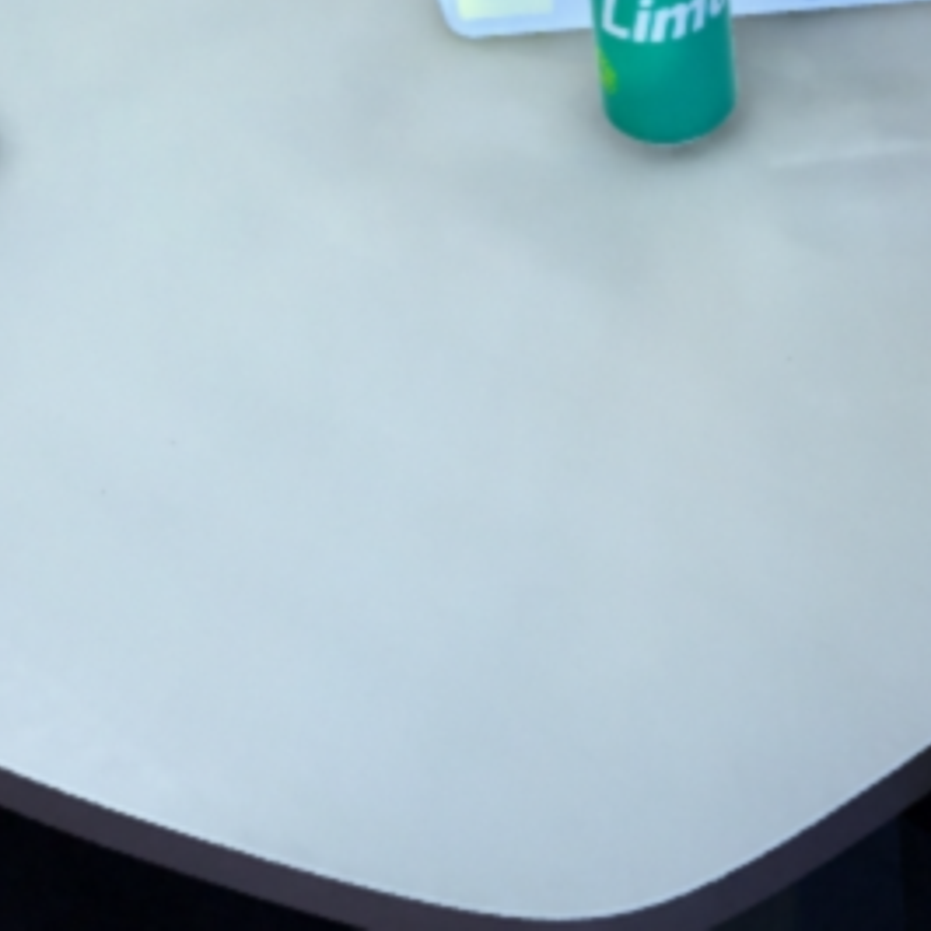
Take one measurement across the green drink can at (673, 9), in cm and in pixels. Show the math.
True size ~ 6.4 cm
Edges: (592, 19), (731, 3)
Apparent size = sqrt((731 - 592)**2 + (19 - 3)**2) = 140 px
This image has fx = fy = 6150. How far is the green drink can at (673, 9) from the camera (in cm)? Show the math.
Distance from the camera = focal length * true size / apparent size = 6150 * 6.4 / 140 = 281.1 cm
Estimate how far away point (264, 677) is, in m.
2.670
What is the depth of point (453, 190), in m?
2.878
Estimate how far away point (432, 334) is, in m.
2.811
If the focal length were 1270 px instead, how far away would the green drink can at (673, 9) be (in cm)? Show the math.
Distance from the camera = focal length * true size / apparent size = 1270 * 6.4 / 140 = 58.1 cm
